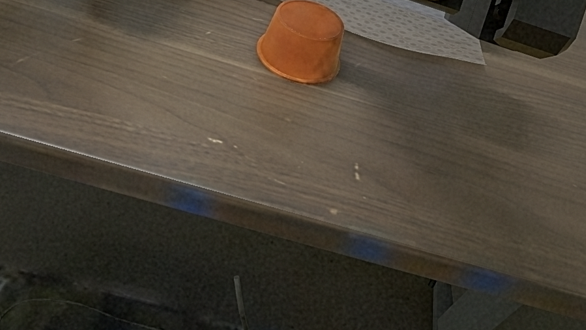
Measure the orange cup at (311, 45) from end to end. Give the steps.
True size ~ 5.4 cm
Opposite edges: (269, 24), (338, 59)
Size in the image = sqrt((338 - 269)**2 + (59 - 24)**2) = 77 px
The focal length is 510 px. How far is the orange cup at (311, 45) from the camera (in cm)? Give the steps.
Distance = focal length * true size / size in the image = 510 * 5.4 / 77 = 35.8 cm
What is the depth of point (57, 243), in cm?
115.5
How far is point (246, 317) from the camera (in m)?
1.139
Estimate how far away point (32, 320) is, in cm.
102.8
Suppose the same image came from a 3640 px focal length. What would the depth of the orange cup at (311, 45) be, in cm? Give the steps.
Distance = focal length * true size / size in the image = 3640 * 5.4 / 77 = 255.3 cm
